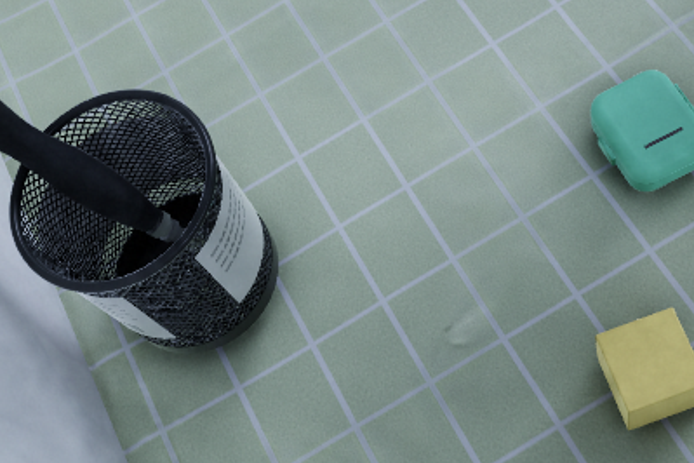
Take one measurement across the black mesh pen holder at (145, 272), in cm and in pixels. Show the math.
Real size ~ 8.6 cm
Edge pixels: (100, 308), (206, 128)
Size in the image = sqrt((206 - 100)**2 + (308 - 128)**2) = 209 px
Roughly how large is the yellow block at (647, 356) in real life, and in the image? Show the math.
Real size ~ 4.4 cm
Edge pixels: (634, 320), (669, 415)
Size in the image = sqrt((669 - 634)**2 + (415 - 320)**2) = 101 px
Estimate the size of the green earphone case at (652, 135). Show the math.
Real size ~ 5.3 cm
Edge pixels: (618, 83), (680, 177)
Size in the image = sqrt((680 - 618)**2 + (177 - 83)**2) = 113 px
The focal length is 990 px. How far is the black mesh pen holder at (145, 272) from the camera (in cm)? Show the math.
Depth = focal length * real size / size in the image = 990 * 8.6 / 209 = 40.7 cm
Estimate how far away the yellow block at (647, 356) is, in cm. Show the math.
Depth = focal length * real size / size in the image = 990 * 4.4 / 101 = 43.1 cm
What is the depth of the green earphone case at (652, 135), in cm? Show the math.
Depth = focal length * real size / size in the image = 990 * 5.3 / 113 = 46.4 cm
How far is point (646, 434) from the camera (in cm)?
41.8
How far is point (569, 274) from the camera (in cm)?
45.2
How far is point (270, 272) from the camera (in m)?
0.469
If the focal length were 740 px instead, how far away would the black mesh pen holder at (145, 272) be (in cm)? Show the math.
Depth = focal length * real size / size in the image = 740 * 8.6 / 209 = 30.4 cm
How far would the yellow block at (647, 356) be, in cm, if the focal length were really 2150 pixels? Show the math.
Depth = focal length * real size / size in the image = 2150 * 4.4 / 101 = 93.7 cm
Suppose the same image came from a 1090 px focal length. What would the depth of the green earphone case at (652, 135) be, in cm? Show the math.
Depth = focal length * real size / size in the image = 1090 * 5.3 / 113 = 51.1 cm
